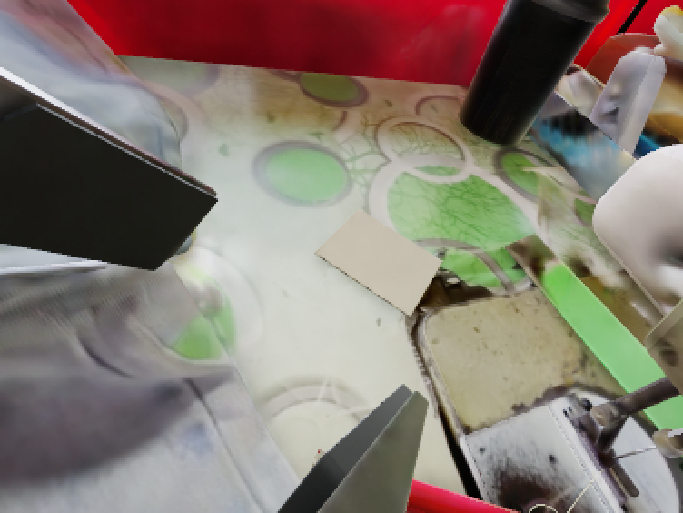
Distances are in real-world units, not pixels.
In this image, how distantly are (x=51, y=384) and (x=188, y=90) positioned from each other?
0.228 meters

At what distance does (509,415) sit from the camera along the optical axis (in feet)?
0.573

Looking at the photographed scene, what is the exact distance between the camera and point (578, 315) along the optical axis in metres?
0.213

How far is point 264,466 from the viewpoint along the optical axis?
14.9cm

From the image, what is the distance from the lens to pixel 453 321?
200mm

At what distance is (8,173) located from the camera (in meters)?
0.072

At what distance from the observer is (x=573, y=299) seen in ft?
0.720

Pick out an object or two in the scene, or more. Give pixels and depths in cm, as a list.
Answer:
- black cylindrical container (518, 57): 26.0 cm
- beige rectangular slab (378, 248): 21.9 cm

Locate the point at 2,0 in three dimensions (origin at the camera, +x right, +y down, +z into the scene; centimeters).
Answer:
(-20.6, -16.1, 23.0)

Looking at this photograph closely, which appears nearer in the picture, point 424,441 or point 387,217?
point 424,441

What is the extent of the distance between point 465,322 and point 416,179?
12.0cm

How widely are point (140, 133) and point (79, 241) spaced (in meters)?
0.147

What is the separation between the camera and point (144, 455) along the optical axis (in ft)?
0.477

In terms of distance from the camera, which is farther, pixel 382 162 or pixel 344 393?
pixel 382 162

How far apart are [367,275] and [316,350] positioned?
0.050m

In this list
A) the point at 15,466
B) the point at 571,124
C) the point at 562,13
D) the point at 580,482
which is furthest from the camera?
the point at 571,124

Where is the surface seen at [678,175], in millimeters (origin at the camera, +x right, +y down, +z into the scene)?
(214, -52, 199)

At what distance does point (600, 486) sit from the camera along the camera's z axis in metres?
0.162
